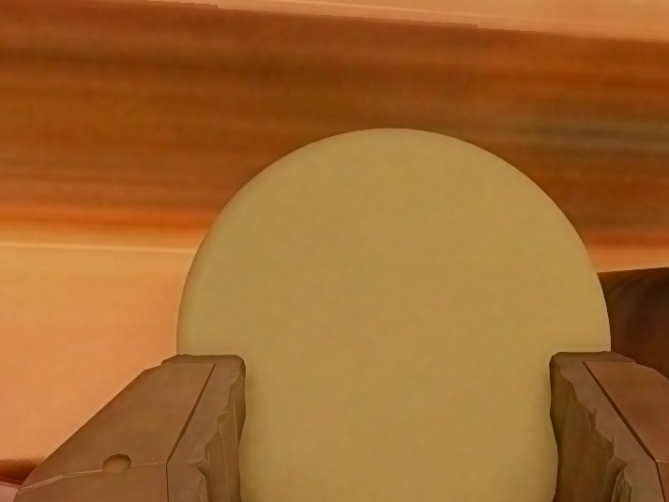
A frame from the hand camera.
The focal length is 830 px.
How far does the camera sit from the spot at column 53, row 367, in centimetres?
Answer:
25.8 centimetres
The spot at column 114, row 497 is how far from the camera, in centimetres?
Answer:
8.6 centimetres
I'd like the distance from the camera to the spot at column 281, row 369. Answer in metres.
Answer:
0.116 metres
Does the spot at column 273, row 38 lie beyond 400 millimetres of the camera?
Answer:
Nope
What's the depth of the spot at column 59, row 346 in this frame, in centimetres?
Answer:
26.0 centimetres
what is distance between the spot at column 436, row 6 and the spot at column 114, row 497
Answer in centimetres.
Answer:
11.0 centimetres
